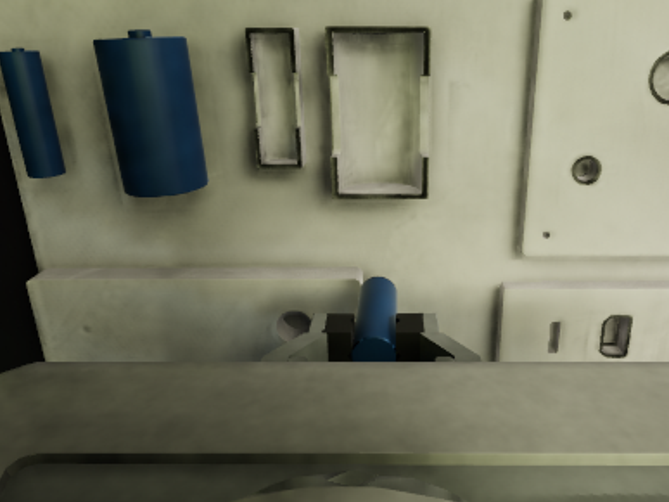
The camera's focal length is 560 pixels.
The direct distance between the thin blue cylinder at pixel (35,101) and the large blue cylinder at pixel (154,111) works out to 5.9 cm.
In this image, the depth of the large blue cylinder at pixel (154,111) is roughly 21.6 cm.
Ranking the thin blue cylinder at pixel (35,101) and pixel (280,424) by depth, the farther comes out as the thin blue cylinder at pixel (35,101).
Pixel (175,89) has a depth from the camera of 21.8 cm.
Pixel (586,179) is at a depth of 23.2 cm.
